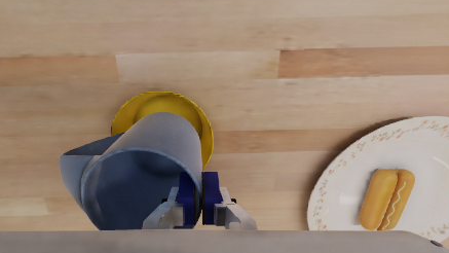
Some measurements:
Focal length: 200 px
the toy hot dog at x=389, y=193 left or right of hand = right
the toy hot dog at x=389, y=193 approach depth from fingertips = 10.5 cm
